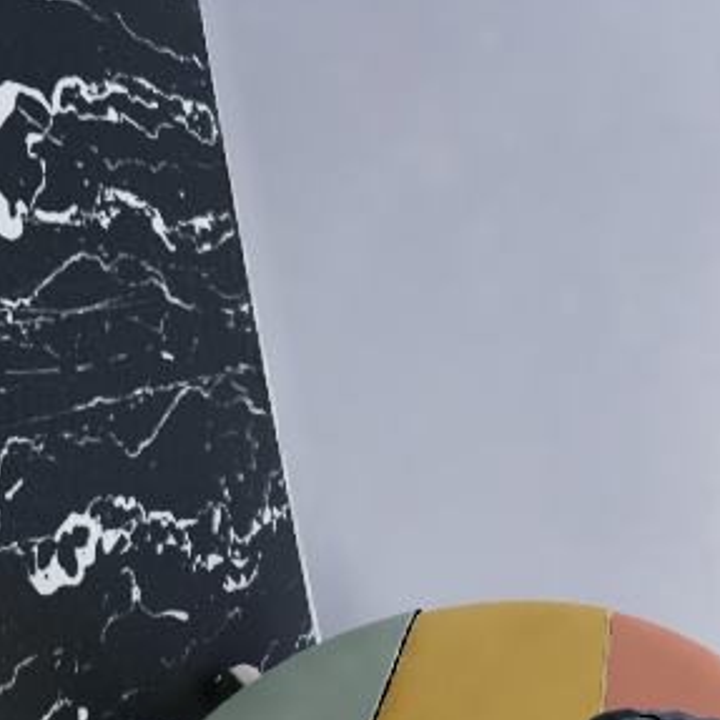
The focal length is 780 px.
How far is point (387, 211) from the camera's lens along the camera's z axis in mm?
427

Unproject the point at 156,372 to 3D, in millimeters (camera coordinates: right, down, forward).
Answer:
(-90, 5, 336)

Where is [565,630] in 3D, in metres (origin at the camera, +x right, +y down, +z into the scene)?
(0.083, 0.106, 0.288)

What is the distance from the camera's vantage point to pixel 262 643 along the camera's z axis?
385mm

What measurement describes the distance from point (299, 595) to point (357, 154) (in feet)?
0.829

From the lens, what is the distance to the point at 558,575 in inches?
17.13

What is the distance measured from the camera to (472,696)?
26.9cm

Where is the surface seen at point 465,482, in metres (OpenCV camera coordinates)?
(0.061, 0.071, 0.443)

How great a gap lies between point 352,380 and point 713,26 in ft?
0.924

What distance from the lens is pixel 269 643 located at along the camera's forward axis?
1.286 ft

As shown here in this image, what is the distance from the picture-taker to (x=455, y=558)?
451 millimetres

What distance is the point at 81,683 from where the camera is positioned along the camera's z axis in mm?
260

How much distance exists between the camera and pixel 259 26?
1.419 feet

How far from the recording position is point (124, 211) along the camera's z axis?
1.075ft
